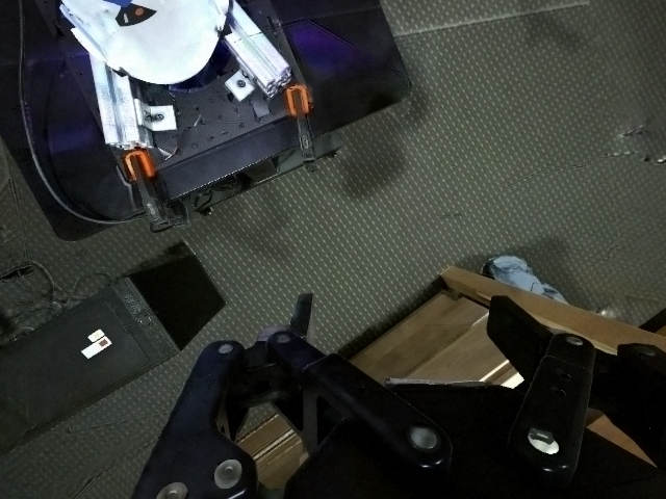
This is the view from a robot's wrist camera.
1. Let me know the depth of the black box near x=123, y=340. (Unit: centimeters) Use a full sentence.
The distance from the camera to the black box near x=123, y=340 is 79.4 cm.
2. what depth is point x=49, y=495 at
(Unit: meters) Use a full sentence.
Measured from the camera, point x=49, y=495 is 1.281 m away.
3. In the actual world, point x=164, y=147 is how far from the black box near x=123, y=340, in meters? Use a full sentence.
The Euclidean distance from point x=164, y=147 to the black box near x=123, y=340 measures 0.564 m.
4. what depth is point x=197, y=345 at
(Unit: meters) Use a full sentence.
The distance between the lens and point x=197, y=345 is 1.271 m.
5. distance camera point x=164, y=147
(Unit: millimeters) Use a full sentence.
Point x=164, y=147 lies at roughly 477 mm from the camera.
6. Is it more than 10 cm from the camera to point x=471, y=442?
No
